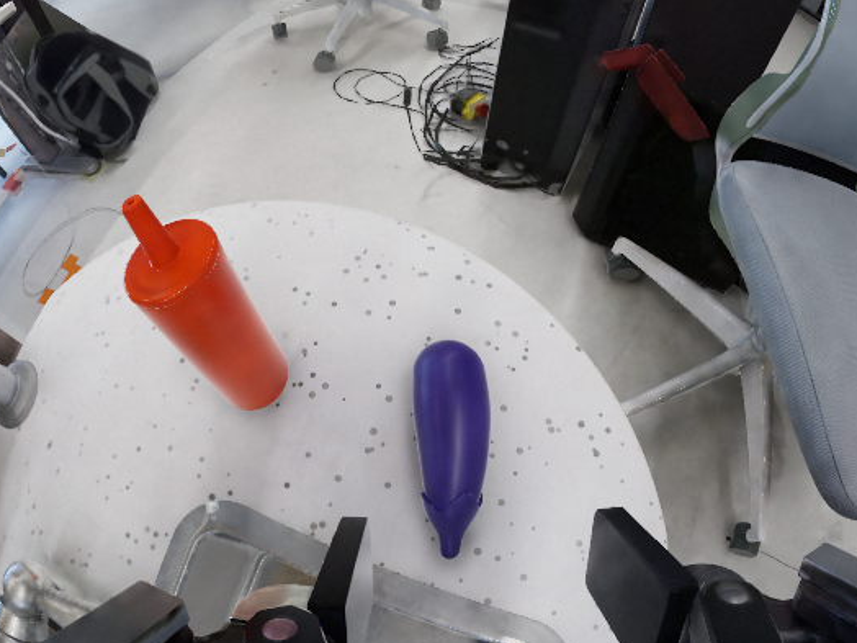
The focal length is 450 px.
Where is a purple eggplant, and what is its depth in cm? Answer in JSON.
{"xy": [457, 408], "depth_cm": 16.6}
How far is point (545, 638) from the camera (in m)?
0.16
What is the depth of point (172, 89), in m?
1.18
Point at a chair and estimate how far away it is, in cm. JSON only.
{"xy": [834, 372], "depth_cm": 31.1}
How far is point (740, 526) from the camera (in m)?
0.65
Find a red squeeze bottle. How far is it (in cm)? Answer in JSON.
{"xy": [242, 346], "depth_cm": 15.5}
